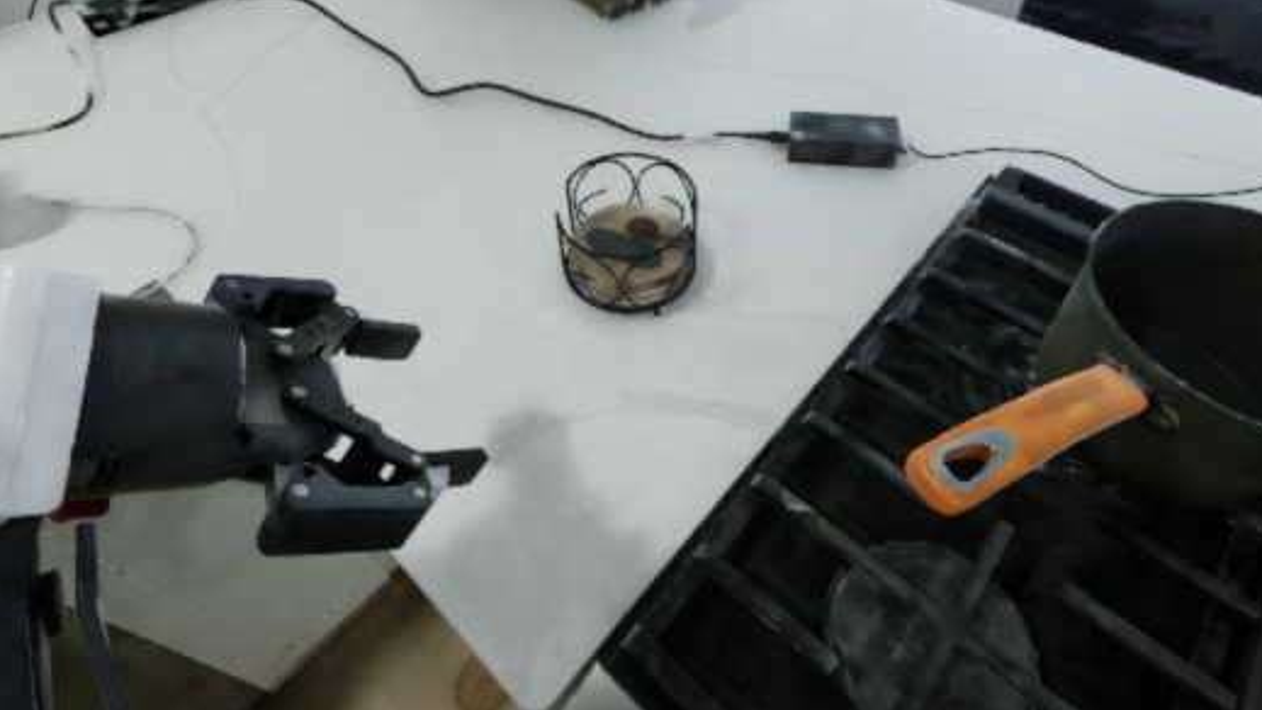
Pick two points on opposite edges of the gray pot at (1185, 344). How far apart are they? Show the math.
True size ≈ 18.6 cm
Edge pixels: (1162, 199), (1171, 503)
Size in the image = √((1171 − 1162)² + (503 − 199)²) = 304 px
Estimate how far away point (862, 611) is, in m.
0.394
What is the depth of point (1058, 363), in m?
0.417
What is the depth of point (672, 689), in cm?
34.7
